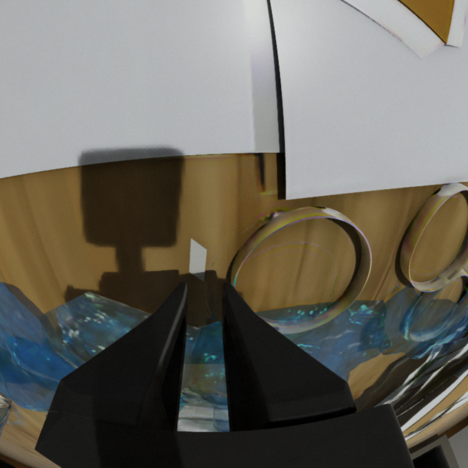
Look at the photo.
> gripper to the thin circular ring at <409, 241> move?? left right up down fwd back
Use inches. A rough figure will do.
The move that takes the tool tip to the thin circular ring at <409, 241>, in its own frame, is 5 in right, 1 in up and 1 in forward.
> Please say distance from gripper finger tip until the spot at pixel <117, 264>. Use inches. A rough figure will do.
The distance separating the spot at pixel <117, 264> from the fingertips is 2 in.
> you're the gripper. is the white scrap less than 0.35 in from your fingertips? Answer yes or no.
No.
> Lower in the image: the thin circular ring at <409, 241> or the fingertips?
The fingertips are lower in the image.
